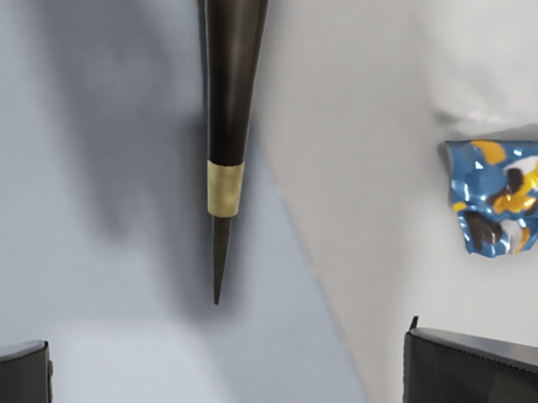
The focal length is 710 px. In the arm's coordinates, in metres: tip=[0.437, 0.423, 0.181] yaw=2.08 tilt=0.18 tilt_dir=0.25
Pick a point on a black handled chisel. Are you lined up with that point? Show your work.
Black handled chisel: pixel (231, 34)
Where the gripper would land: (249, 130)
Offset right in the picture ~ -0.004 m
Offset up in the picture ~ 0.031 m
Picture right, in the arm's axes = (cos(yaw), sin(yaw)) = (cos(2.08), sin(2.08)) = (-0.487, 0.873)
Picture up, in the arm's axes = (-sin(yaw), cos(yaw)) = (-0.873, -0.487)
Move = offset right * picture right + offset up * picture up = -0.004 * (-0.487, 0.873) + 0.031 * (-0.873, -0.487) = (-0.025, -0.019) m
New position = tip + move = (0.437, 0.423) + (-0.025, -0.019) = (0.412, 0.404) m
Length of the move = sqrt((-0.025)**2 + (-0.019)**2) = 0.031 m
Lined up (within 0.02 m)? 0.031 >= 0.02, so no
